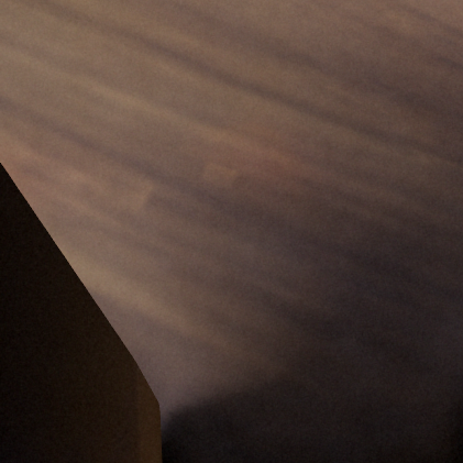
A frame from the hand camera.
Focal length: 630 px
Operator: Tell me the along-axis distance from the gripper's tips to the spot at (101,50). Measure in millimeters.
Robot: 47 millimetres
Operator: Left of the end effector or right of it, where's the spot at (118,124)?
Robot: left
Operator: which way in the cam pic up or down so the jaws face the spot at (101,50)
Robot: up
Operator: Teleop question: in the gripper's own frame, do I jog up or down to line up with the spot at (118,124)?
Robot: up
